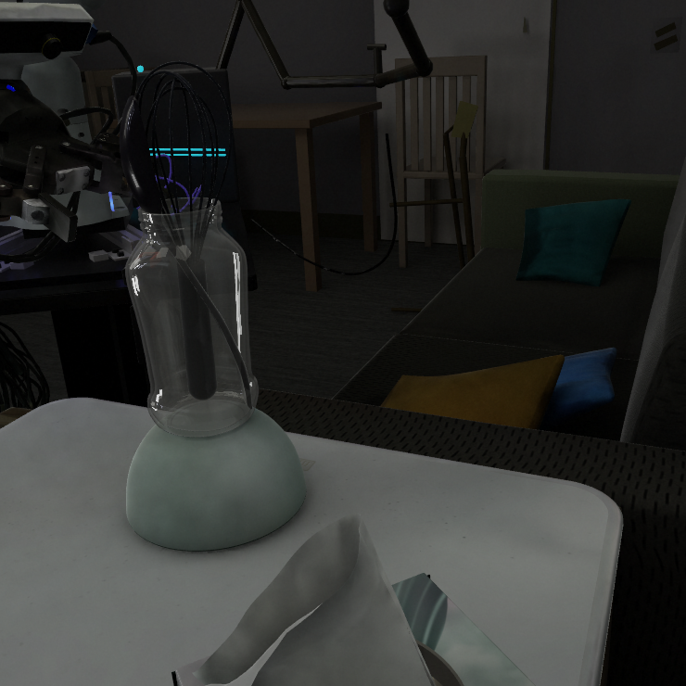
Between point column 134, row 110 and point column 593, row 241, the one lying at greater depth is point column 593, row 241.
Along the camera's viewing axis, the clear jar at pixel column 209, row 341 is 54.9 centimetres out.
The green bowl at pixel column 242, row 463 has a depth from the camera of 57.5 centimetres.
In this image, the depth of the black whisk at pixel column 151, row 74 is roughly 50.6 centimetres.
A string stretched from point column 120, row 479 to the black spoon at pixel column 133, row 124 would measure 31.9 centimetres.
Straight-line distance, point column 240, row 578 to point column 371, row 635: 30.6 centimetres.
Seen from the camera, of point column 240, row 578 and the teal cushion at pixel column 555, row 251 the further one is the teal cushion at pixel column 555, row 251.
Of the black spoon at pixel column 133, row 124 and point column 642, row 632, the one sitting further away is point column 642, row 632.
